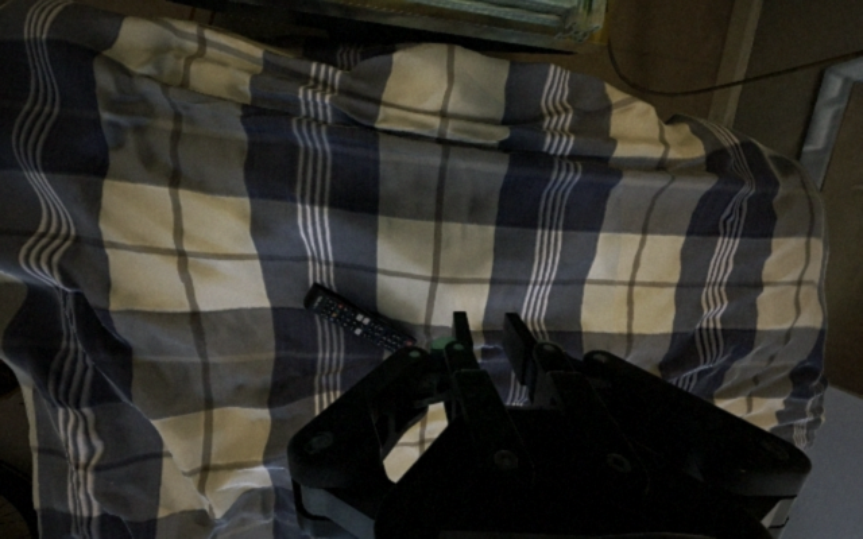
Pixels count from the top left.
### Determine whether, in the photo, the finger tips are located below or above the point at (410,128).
In the photo, the finger tips are below the point at (410,128).

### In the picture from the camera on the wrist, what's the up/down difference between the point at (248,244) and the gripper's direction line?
Estimate: 0.7 cm up.

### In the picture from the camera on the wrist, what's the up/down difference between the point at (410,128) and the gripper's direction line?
Estimate: 14.5 cm up.

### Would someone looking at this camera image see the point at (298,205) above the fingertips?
Yes.

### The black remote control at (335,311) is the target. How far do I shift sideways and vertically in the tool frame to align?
Shift 16.7 cm to the left and 9.0 cm down.

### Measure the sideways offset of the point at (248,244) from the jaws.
Estimate: 26.3 cm to the left.

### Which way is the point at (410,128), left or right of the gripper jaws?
Left, judging by the image.

